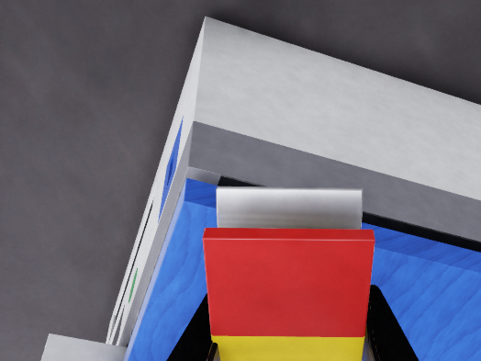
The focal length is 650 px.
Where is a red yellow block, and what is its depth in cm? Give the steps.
Pixel: (313, 300)
Edges: (205, 273), (371, 275)
Size in the image = sqrt((371 - 205)^2 + (275 - 273)^2) = 166 px
Real size: about 2.6 cm
Depth = focal length * real size / size in the image = 650 * 2.6 / 166 = 10.2 cm
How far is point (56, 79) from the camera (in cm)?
25.8
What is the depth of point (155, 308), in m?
0.181
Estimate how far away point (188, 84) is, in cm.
23.7
